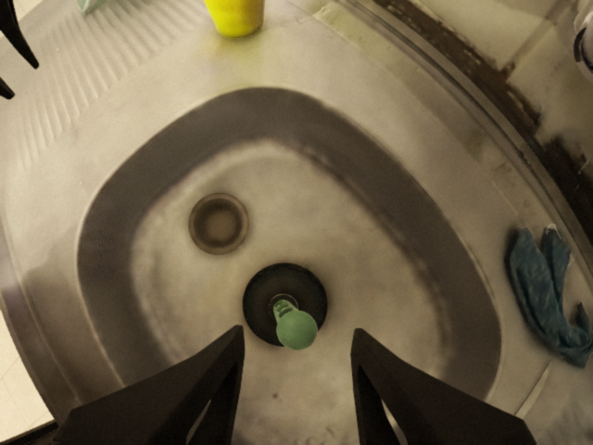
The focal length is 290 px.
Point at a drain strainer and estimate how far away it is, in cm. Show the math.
Location: (212, 234)
Opposite edges: (218, 192), (218, 254)
Size in pixels = 254 - 192 = 62 px
Physical size ≈ 6.9 cm
Depth = focal length * physical size / size in pixels = 290 * 6.9 / 62 = 32.3 cm
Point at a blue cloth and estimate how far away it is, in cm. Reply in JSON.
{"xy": [546, 320], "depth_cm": 19.3}
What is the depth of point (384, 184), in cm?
28.4
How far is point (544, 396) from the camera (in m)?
0.189
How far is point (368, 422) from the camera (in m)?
0.079
